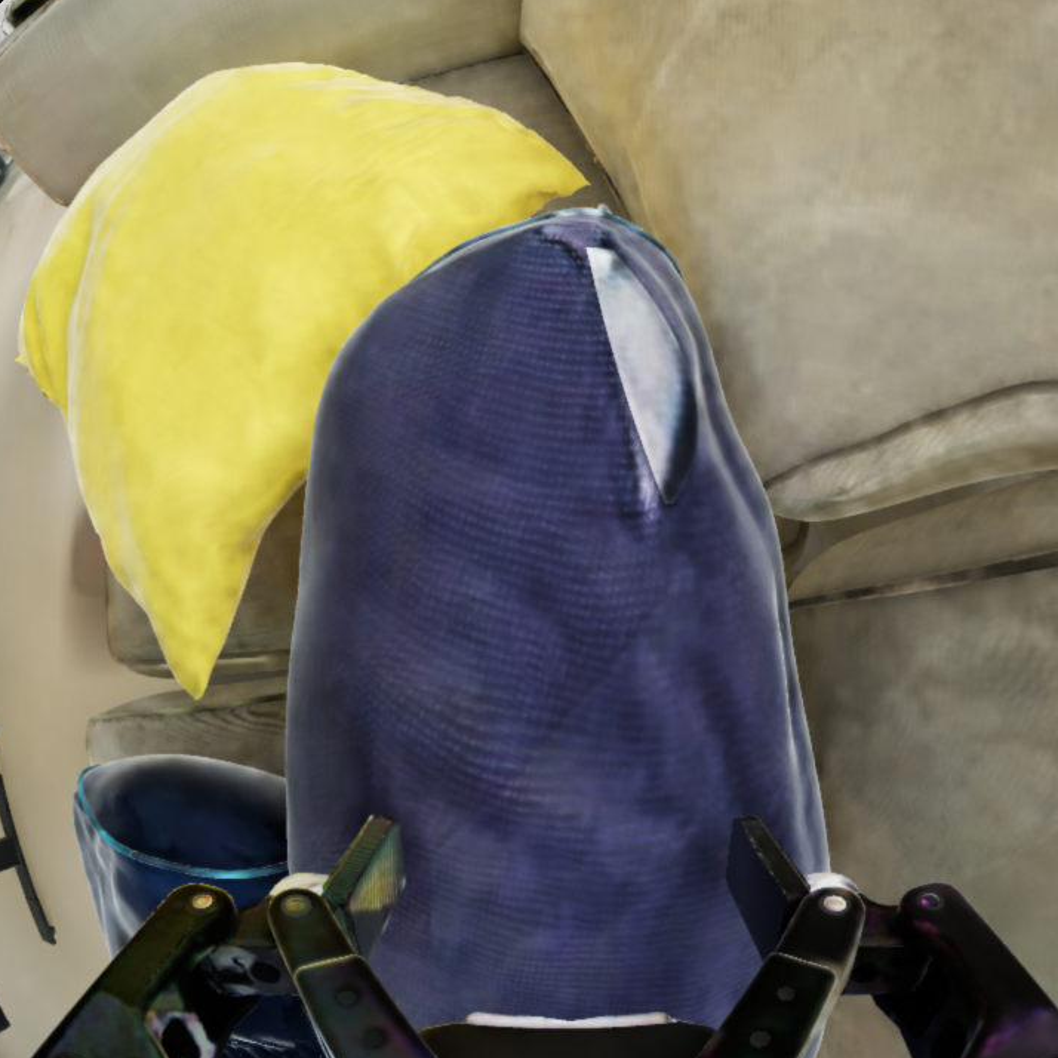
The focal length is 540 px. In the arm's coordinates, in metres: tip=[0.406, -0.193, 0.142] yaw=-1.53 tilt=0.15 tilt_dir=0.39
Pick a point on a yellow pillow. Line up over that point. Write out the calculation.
Yellow pillow: pixel (298, 200)
Going straight down, the gripper lands at: (575, 729)
Error right in the image ≈ -0.128 m
Error up in the image ≈ 0.250 m
Image right, in the arm's axes = (cos(yaw), sin(yaw)) = (cos(-1.53), sin(-1.53)) = (0.041, -0.999)
Image up, in the arm's axes = (-sin(yaw), cos(yaw)) = (0.999, 0.041)
Move = error right · image right + error up · image up = -0.128 · (0.041, -0.999) + 0.250 · (0.999, 0.041) = (0.245, 0.138) m
Goal = tip + move = (0.406, -0.193) + (0.245, 0.138) = (0.651, -0.055) m
Length of the move = √(0.245² + 0.138²) = 0.281 m
Already lined up (within 0.02 m)? 0.281 ≥ 0.02, so no
